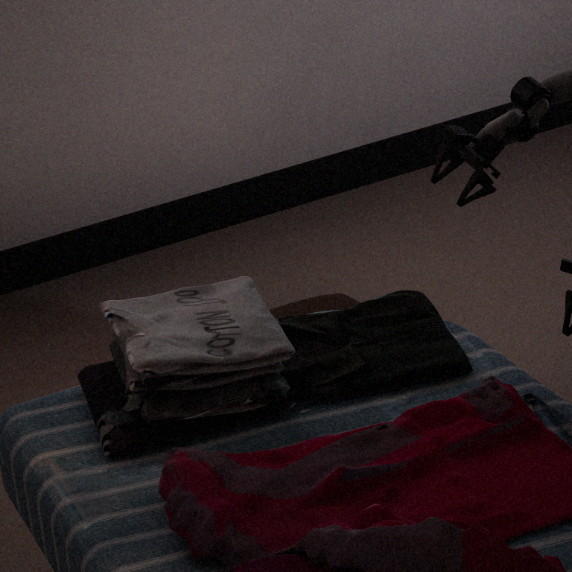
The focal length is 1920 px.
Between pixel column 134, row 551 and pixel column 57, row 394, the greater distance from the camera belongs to pixel column 57, row 394.
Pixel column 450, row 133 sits 3.7 m from the camera.
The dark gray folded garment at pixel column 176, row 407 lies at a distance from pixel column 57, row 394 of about 0.3 m.
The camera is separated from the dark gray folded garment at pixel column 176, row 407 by 3.3 m.
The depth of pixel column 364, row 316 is 3.6 m.
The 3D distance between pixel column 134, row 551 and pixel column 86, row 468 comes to 0.3 m.
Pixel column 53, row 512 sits 3.2 m from the camera.
